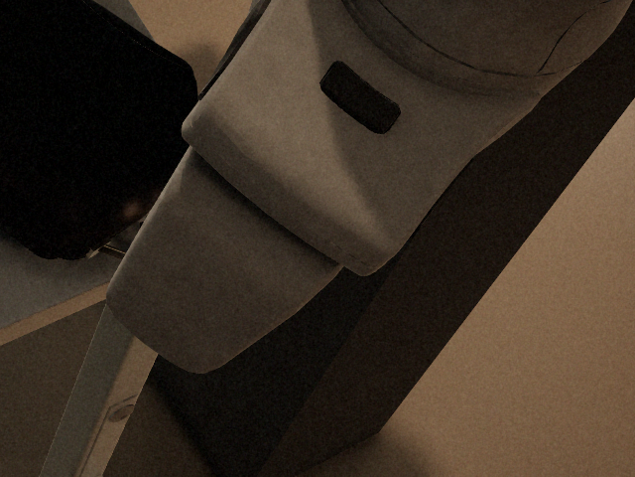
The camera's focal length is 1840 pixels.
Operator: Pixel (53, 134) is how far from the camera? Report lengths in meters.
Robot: 0.61 m
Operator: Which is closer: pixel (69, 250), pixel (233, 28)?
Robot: pixel (69, 250)
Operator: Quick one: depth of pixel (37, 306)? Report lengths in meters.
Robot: 0.62 m
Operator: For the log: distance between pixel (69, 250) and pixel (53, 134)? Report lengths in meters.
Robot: 0.04 m
